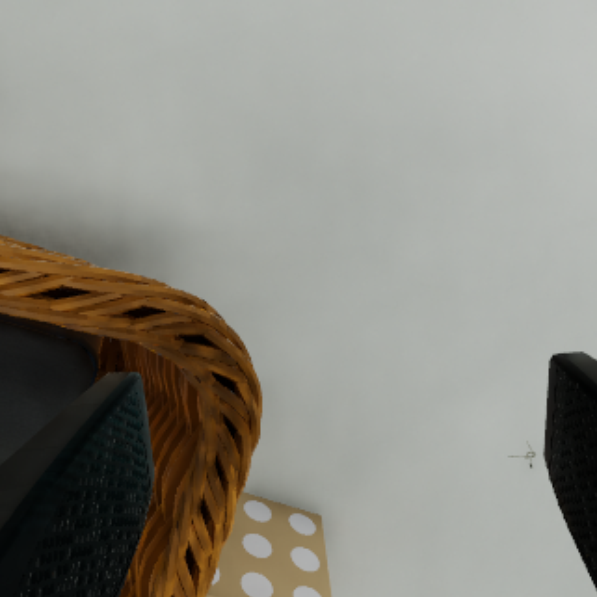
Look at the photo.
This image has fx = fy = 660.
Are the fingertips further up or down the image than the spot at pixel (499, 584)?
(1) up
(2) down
1

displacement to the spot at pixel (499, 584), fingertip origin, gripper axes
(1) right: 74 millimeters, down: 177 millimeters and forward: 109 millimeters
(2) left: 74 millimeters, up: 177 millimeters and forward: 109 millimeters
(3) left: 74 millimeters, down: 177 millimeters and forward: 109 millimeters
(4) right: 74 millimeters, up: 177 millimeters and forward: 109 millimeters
1

